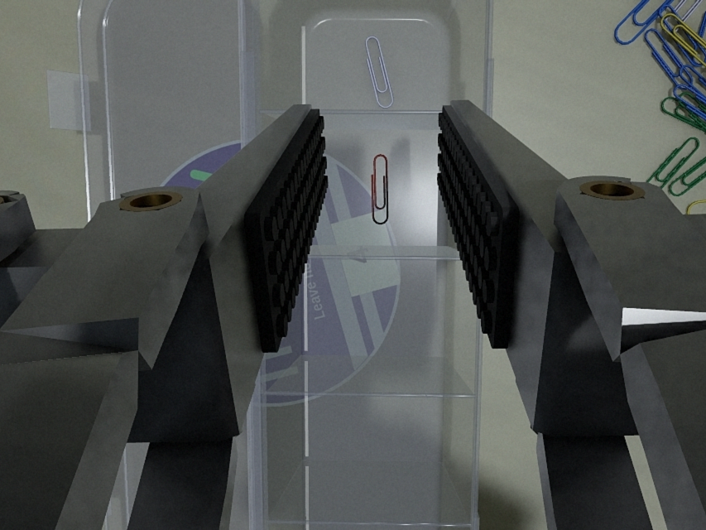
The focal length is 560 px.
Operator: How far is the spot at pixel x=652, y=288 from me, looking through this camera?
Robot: 3.5 cm
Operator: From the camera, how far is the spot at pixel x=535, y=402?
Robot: 6.0 cm
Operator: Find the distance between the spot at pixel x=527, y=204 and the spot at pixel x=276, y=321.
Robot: 3.6 cm
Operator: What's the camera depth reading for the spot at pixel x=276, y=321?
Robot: 7.6 cm
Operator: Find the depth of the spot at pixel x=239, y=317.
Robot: 6.5 cm
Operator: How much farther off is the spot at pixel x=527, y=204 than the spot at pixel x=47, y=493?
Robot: 4.1 cm
